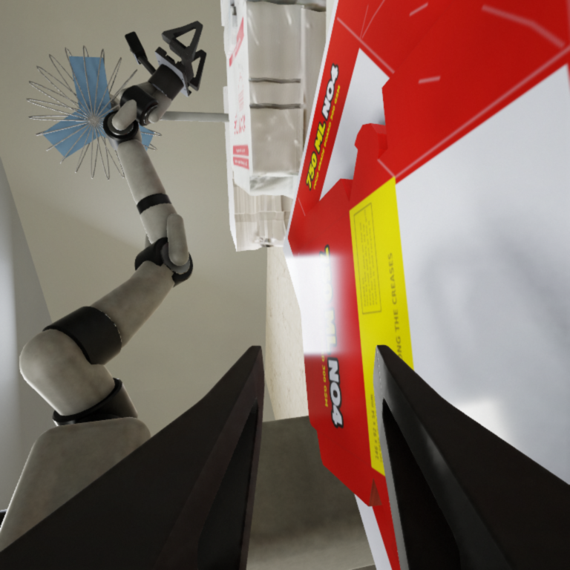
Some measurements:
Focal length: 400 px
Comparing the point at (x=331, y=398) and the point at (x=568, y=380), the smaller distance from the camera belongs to the point at (x=568, y=380).
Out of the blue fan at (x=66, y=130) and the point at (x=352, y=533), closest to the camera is the point at (x=352, y=533).
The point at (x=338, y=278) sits twenty-seven centimetres from the camera.
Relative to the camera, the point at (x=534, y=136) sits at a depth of twelve centimetres.
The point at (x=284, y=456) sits forty-eight centimetres from the camera.
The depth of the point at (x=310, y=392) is thirty-four centimetres.
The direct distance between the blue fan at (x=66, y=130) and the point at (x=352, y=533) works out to one hundred forty-six centimetres.
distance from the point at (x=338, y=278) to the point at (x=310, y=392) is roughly twelve centimetres
